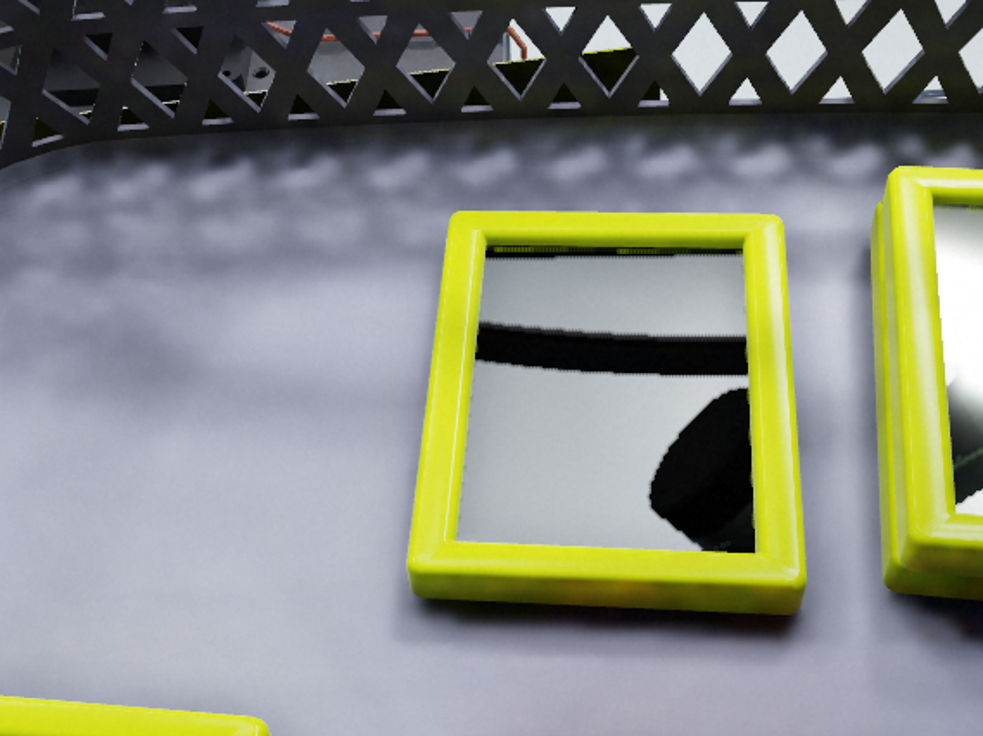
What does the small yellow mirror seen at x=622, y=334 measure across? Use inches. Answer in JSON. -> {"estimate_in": 1.6}
